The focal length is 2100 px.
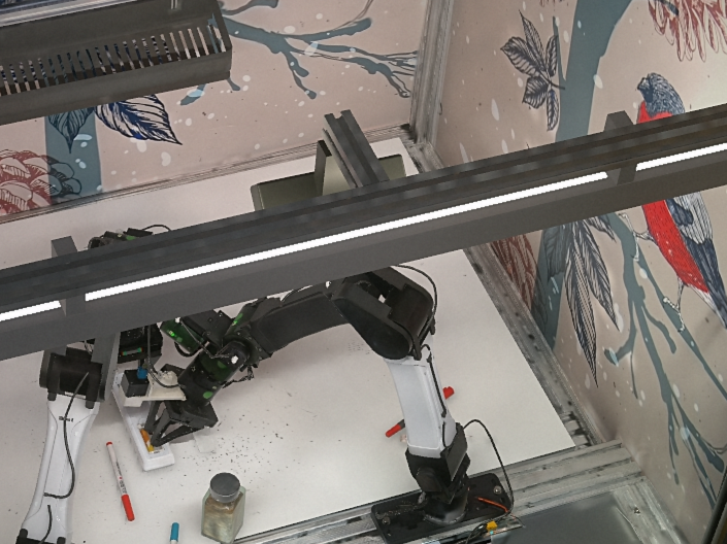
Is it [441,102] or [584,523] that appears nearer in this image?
[584,523]

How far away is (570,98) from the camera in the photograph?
3.02 metres

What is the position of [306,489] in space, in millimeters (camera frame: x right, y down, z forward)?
(-83, 318, 3064)

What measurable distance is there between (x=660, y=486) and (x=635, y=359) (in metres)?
0.20

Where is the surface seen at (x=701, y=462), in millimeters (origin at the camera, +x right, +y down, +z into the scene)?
(471, 265, 2936)

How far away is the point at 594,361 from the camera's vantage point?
3189 mm

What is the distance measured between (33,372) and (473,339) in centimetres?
68.4

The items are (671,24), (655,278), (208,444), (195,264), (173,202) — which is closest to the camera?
(195,264)

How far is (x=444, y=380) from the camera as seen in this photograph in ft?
10.60

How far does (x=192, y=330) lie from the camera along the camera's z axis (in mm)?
2969

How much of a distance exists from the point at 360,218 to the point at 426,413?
33.40 inches

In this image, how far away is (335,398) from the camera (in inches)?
125.44

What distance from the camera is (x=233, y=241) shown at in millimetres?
2019

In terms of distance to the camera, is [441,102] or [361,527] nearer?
[361,527]

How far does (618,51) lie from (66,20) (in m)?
0.82

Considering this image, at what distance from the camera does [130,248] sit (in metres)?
2.00

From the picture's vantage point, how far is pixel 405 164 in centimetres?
354.2
